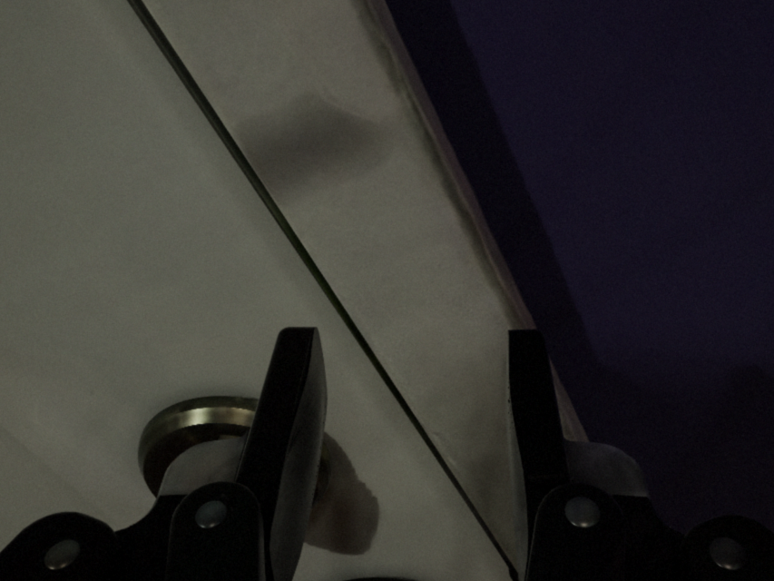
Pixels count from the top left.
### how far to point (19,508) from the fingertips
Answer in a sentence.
Point (19,508) sits 8.9 inches from the gripper's fingertips.

